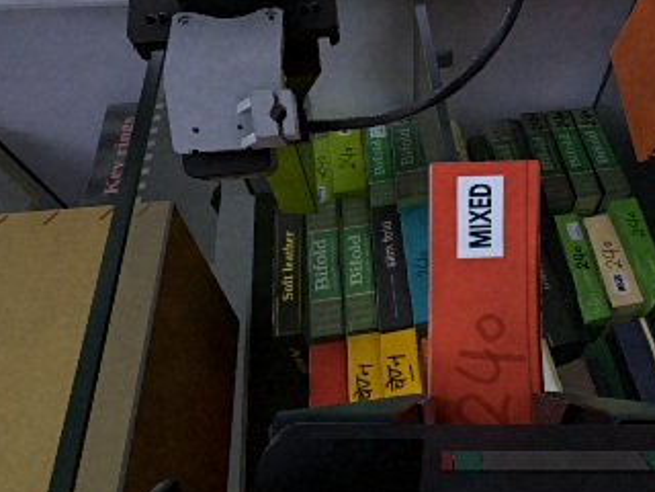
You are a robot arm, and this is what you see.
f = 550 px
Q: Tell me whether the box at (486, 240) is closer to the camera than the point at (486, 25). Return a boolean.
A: true
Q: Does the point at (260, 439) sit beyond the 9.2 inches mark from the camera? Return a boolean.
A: true
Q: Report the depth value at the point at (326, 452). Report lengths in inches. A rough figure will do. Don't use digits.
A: three inches
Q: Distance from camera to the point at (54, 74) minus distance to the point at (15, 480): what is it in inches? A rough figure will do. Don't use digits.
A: nine inches
